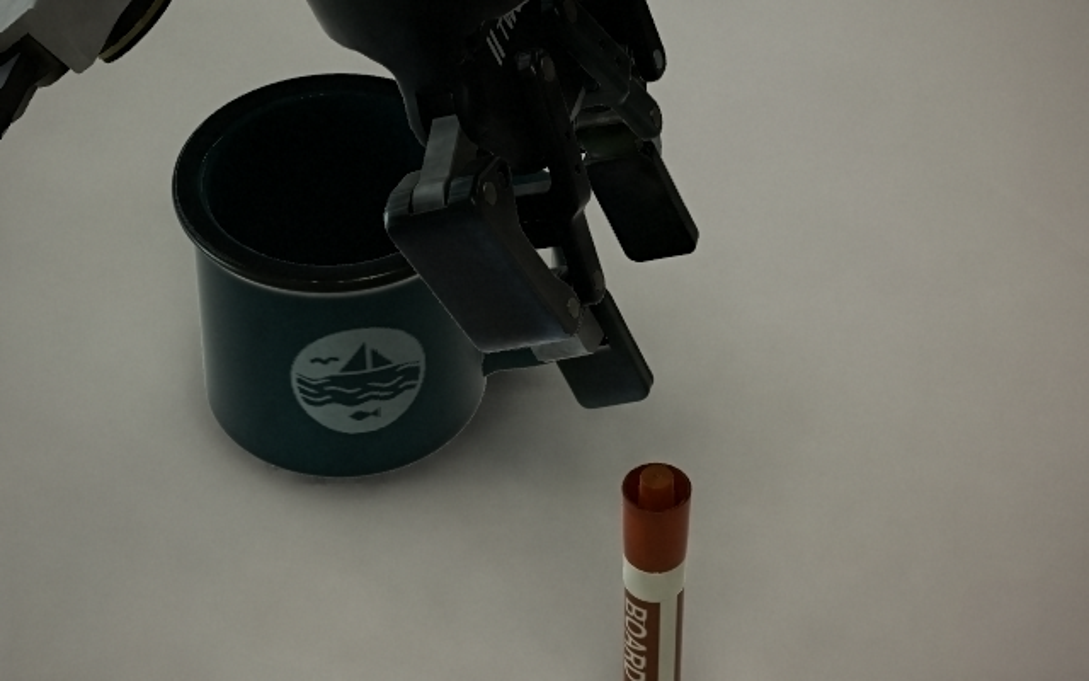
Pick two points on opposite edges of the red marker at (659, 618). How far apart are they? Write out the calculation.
Physical span ≈ 1.7 cm
Opposite edges: (624, 618), (683, 618)
Span in the image = 683 - 624 = 59 px
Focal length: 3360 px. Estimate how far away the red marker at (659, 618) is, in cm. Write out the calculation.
Depth = focal length * physical span / span in the image = 3360 * 1.7 / 59 = 96.8 cm
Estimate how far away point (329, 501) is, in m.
1.104
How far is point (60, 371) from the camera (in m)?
1.148
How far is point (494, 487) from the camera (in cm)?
110.8
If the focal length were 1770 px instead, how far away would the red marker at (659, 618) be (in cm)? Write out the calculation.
Depth = focal length * physical span / span in the image = 1770 * 1.7 / 59 = 51.0 cm
